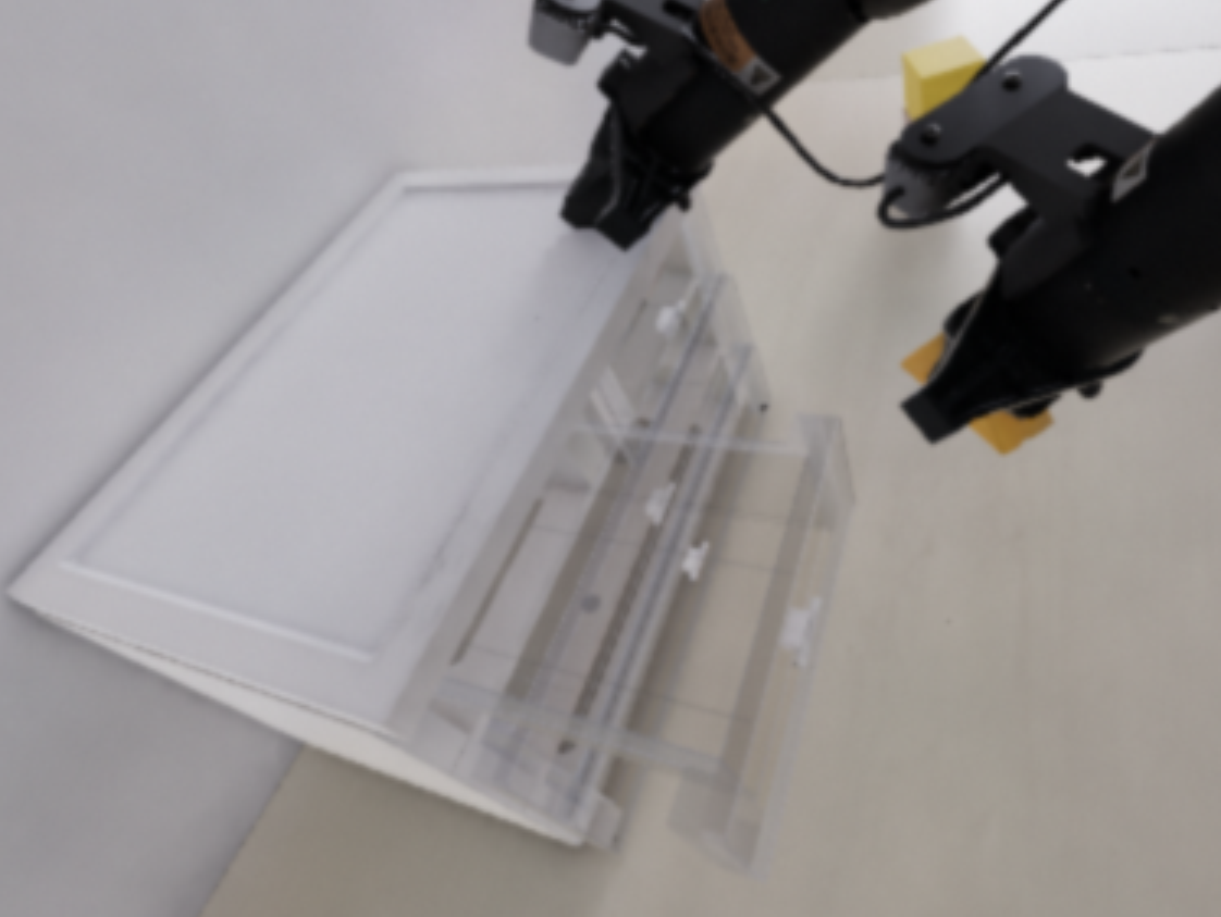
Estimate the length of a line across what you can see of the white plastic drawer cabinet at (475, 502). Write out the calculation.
Real span ≈ 29.9 cm
Edge pixels: (374, 769), (581, 228)
Span in the image = √((581 - 374)² + (769 - 228)²) = 579 px
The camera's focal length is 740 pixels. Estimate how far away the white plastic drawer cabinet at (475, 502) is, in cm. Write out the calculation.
Depth = focal length × real span / span in the image = 740 × 29.9 / 579 = 38.2 cm
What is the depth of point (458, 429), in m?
0.358
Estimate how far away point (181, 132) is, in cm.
41.8
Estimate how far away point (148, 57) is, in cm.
40.0
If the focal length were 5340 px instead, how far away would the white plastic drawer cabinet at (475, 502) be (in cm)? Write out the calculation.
Depth = focal length × real span / span in the image = 5340 × 29.9 / 579 = 275.8 cm
